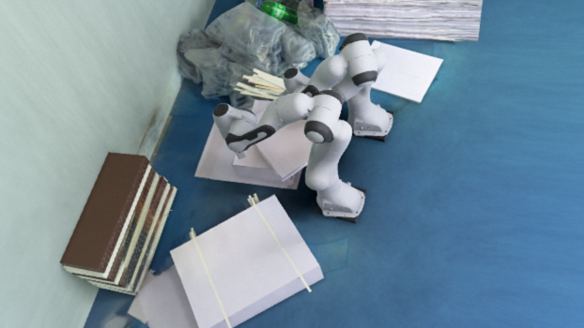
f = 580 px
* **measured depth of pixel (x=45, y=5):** 7.3 ft
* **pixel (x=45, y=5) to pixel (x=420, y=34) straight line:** 6.1 ft
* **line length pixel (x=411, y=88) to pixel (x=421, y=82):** 0.2 ft
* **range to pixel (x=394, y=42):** 10.4 ft
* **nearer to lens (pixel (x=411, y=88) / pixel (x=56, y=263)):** pixel (x=56, y=263)
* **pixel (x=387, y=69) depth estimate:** 10.1 ft
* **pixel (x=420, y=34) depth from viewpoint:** 10.2 ft
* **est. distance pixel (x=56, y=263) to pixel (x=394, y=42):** 6.7 ft
